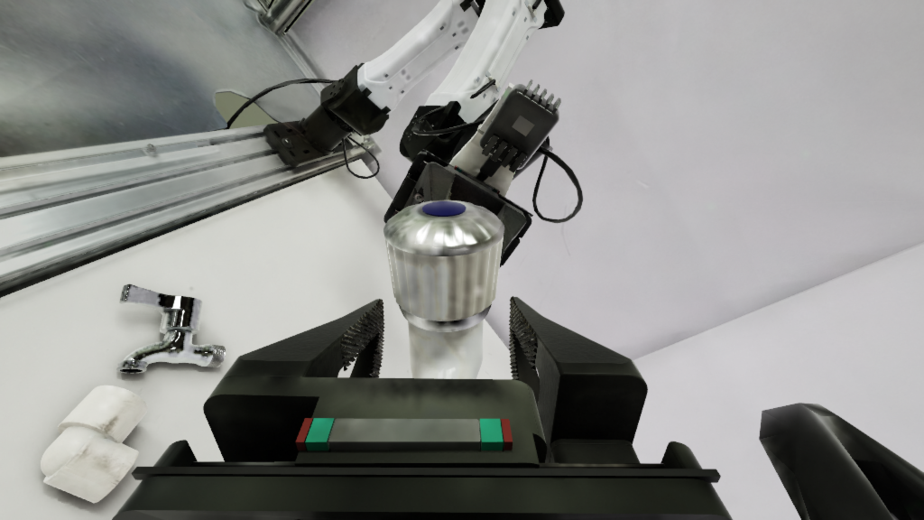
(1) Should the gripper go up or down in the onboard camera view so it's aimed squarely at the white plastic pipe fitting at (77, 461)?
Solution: Down
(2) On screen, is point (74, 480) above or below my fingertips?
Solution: Below
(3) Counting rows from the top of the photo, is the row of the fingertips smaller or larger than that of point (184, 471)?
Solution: Smaller
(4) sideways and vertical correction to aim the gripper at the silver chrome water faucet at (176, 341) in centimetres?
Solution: 23.9 cm to the left, then 11.6 cm down
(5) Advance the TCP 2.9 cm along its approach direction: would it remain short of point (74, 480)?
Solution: No
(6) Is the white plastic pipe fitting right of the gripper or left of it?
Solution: Left
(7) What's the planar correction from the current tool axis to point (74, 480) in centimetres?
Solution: 23.4 cm to the left, then 13.4 cm down
